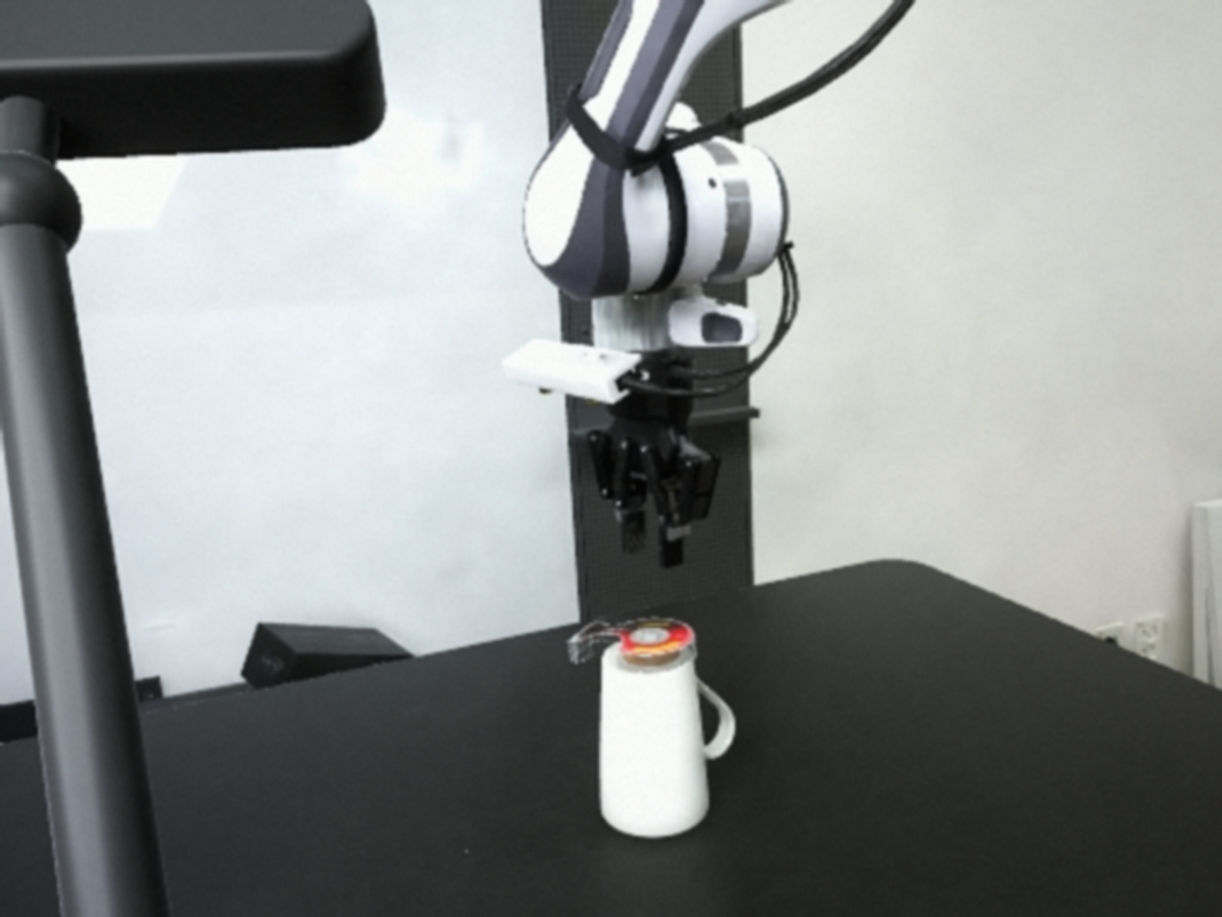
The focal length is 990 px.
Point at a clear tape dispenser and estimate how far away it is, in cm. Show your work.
Position in the image: (655, 638)
Endpoints: (568, 645), (694, 645)
Size in the image = 694 - 568 = 126 px
Actual size ~ 9.4 cm
Depth = focal length * actual size / size in the image = 990 * 9.4 / 126 = 73.9 cm
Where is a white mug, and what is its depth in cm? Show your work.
Position in the image: (633, 782)
Endpoints: (664, 835), (668, 671)
Size in the image = sqrt((668 - 664)**2 + (835 - 671)**2) = 164 px
Actual size ~ 12.6 cm
Depth = focal length * actual size / size in the image = 990 * 12.6 / 164 = 76.1 cm
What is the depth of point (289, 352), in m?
1.367
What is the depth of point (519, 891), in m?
0.683
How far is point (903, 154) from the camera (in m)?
1.641
